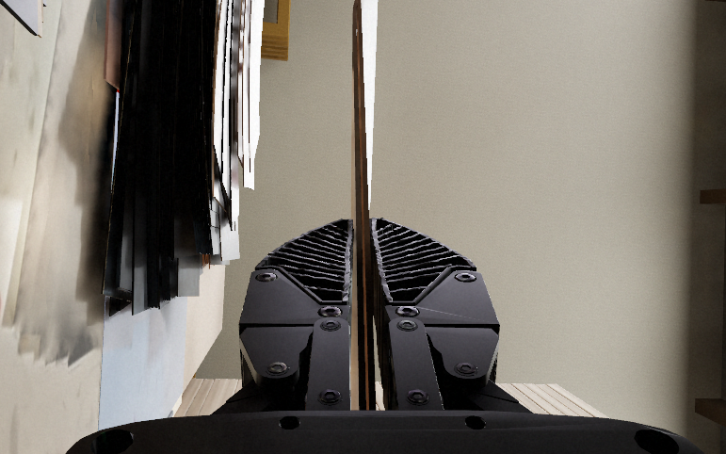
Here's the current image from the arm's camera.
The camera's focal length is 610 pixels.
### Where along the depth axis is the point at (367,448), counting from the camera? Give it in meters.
0.077m

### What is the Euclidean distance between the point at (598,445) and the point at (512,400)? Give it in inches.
1.5in

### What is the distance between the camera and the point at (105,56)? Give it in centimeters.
63.4cm

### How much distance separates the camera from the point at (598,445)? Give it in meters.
0.078m

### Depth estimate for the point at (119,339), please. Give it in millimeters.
751mm

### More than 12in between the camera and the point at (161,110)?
Yes

